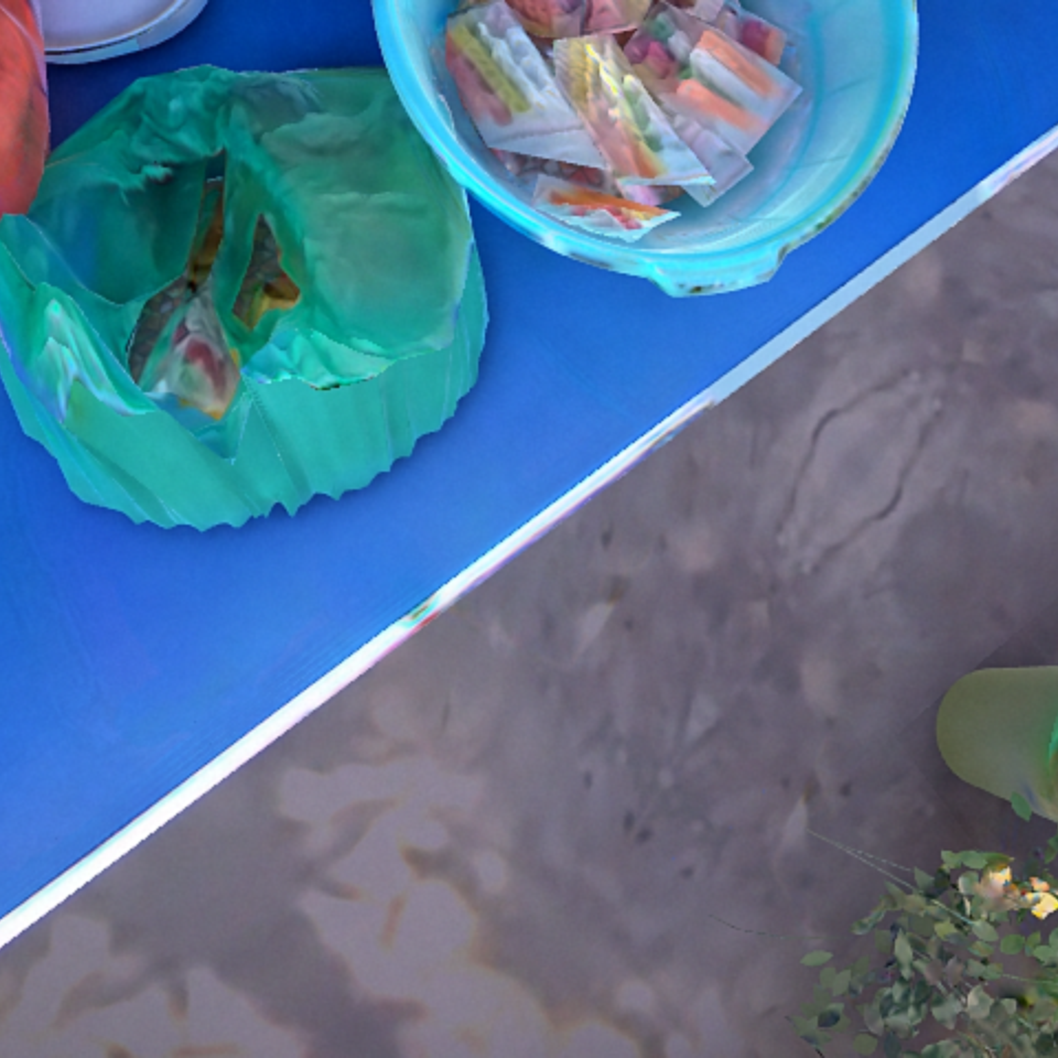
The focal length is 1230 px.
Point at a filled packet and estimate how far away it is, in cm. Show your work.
Location: (589, 69)
Edges: (567, 39), (669, 185)
Span in pixels = sqrt((669 - 567)**2 + (185 - 39)**2) = 178 px
Physical span ~ 10.1 cm
Depth = focal length * physical span / span in pixels = 1230 * 10.1 / 178 = 69.8 cm
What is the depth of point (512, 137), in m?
0.705
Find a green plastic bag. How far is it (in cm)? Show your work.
Location: (353, 366)
Edges: (0, 373), (469, 208)
Span in pixels = sqrt((469 - 0)**2 + (373 - 208)**2) = 497 px
Physical span ~ 26.3 cm
Depth = focal length * physical span / span in pixels = 1230 * 26.3 / 497 = 65.1 cm
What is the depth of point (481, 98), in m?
0.700
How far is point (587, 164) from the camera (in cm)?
70.7
